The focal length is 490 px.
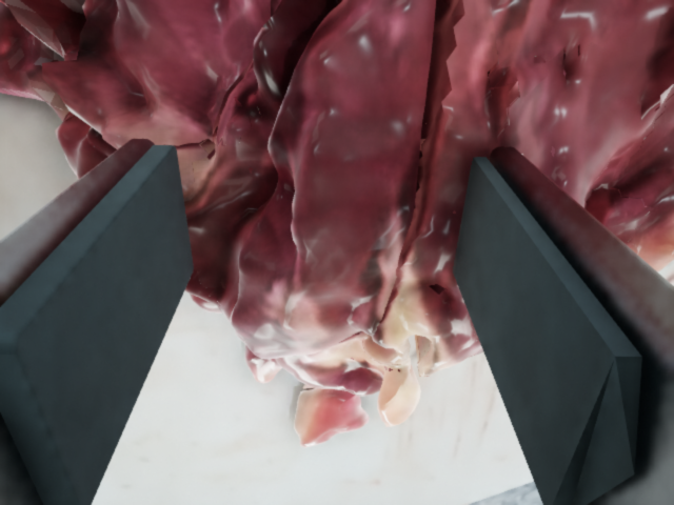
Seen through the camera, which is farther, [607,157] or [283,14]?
[607,157]

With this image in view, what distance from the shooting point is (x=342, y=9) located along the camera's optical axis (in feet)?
0.213

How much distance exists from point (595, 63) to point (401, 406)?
3.45 inches

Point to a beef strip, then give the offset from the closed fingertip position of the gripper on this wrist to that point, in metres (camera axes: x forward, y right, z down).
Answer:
[355,79], offset (-0.014, 0.004, -0.016)

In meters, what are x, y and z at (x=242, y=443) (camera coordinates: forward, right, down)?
(0.206, -0.039, 0.080)

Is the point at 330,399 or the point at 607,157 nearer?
the point at 607,157

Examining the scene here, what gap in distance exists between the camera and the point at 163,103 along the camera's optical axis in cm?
8.3

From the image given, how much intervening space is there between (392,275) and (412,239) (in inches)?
0.45

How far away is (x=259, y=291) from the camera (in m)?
0.086

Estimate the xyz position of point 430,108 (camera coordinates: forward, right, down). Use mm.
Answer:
(76, 14, -22)

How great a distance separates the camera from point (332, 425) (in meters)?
0.190

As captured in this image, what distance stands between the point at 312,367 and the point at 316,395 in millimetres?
28

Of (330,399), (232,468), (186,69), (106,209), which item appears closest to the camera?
(106,209)

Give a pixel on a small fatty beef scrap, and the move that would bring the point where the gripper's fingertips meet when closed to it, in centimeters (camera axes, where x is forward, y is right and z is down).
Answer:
(333,415), offset (11.0, 0.1, 6.8)

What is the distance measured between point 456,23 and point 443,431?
7.90 inches

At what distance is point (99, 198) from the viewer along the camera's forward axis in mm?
54

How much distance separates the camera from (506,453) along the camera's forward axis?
0.241 meters

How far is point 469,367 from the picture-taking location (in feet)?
0.684

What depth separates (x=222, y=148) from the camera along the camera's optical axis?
0.088 metres
